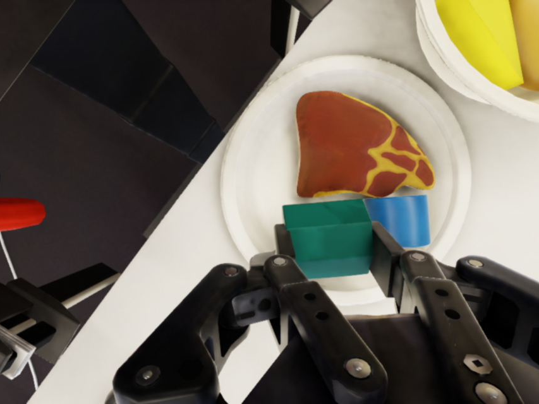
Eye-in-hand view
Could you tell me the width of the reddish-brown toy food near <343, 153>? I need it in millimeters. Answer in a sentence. The width of the reddish-brown toy food near <343, 153> is 70 millimeters.
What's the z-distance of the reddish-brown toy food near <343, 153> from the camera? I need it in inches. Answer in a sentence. Looking through the camera, the reddish-brown toy food near <343, 153> is about 8 inches away.
